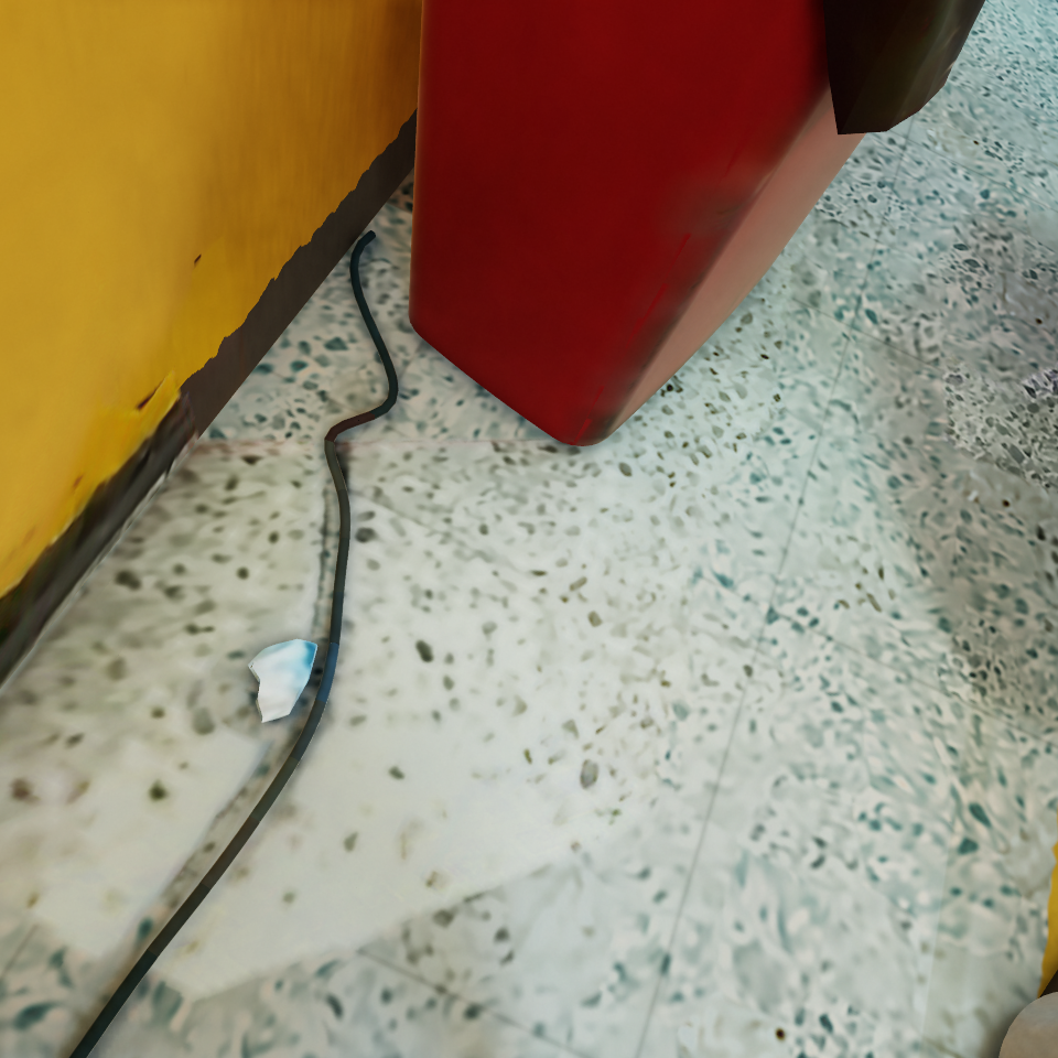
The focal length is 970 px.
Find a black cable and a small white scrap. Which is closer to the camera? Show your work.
Black cable: at (137, 969), depth: about 49.6 cm
Small white scrap: at (274, 670), depth: about 60.1 cm
Depths: 49.6 < 60.1
Answer: black cable
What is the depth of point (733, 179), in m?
0.516
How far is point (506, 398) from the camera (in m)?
0.757
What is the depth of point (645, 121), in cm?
51.2
